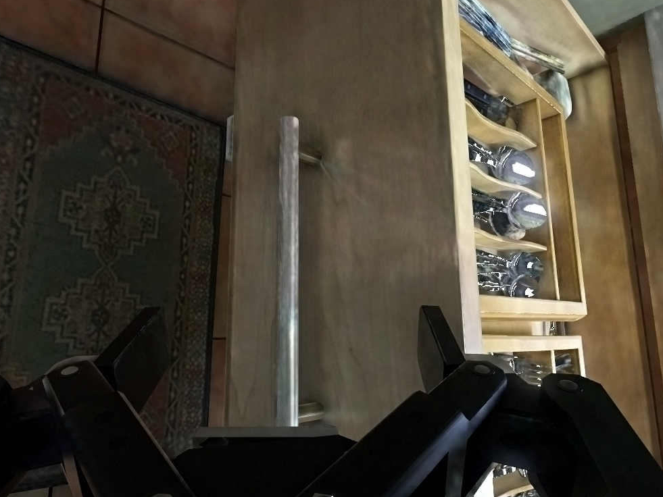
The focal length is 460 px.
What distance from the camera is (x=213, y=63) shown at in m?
1.184

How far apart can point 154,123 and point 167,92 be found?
0.306 feet

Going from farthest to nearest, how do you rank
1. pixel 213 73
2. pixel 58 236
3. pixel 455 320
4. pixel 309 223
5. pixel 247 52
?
pixel 213 73 > pixel 58 236 > pixel 247 52 > pixel 309 223 > pixel 455 320

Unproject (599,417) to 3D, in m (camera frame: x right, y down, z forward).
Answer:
(0.055, 0.035, 0.095)

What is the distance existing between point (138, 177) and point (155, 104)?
0.182 meters

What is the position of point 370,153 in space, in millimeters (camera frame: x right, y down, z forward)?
(22, -55, 269)

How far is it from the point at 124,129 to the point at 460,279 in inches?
37.81

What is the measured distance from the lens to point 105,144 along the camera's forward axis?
95.9 centimetres

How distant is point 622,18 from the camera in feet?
2.156

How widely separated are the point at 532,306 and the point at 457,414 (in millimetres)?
438

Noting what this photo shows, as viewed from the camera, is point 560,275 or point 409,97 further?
point 560,275

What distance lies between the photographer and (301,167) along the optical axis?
0.311 metres

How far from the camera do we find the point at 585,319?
675 mm

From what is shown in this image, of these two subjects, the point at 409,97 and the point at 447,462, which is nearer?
the point at 447,462

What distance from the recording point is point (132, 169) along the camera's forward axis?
992 millimetres

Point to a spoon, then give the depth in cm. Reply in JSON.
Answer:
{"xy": [531, 212], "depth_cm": 55.5}

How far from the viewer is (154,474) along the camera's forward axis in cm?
7.7

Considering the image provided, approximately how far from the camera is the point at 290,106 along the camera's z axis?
328mm
